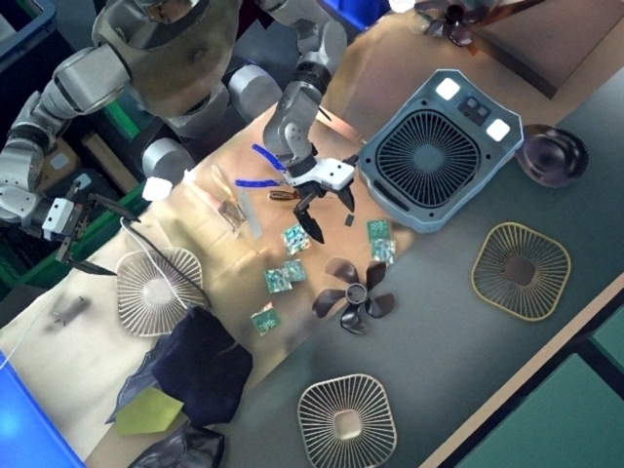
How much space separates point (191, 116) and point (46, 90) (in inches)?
12.78

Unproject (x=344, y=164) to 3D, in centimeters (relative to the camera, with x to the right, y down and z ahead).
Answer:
(5.1, -10.9, 110.0)

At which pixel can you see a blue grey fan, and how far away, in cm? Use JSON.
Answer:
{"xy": [461, 124], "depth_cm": 125.6}

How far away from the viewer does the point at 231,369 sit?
3.898 feet

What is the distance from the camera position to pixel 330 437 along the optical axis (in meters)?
1.160

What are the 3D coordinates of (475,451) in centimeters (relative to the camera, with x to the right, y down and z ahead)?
(27.0, 36.0, 116.1)

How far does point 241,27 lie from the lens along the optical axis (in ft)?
6.890

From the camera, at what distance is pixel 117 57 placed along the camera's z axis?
980 millimetres

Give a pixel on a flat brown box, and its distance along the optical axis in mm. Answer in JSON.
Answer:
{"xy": [531, 38], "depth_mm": 1302}

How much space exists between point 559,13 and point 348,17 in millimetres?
612

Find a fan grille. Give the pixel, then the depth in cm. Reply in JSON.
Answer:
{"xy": [520, 266], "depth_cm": 122.8}

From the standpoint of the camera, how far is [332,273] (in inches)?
48.40

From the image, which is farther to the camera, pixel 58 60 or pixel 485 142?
pixel 58 60

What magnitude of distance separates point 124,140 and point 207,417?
958mm

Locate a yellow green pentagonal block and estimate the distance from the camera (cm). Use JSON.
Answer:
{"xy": [137, 411], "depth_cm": 117.7}

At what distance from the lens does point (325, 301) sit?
1.221 meters

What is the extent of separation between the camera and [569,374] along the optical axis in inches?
46.78

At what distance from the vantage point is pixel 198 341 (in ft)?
3.893

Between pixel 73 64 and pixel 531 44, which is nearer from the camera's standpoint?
pixel 73 64

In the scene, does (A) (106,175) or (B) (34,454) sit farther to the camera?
(A) (106,175)

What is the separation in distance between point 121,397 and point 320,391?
0.335m
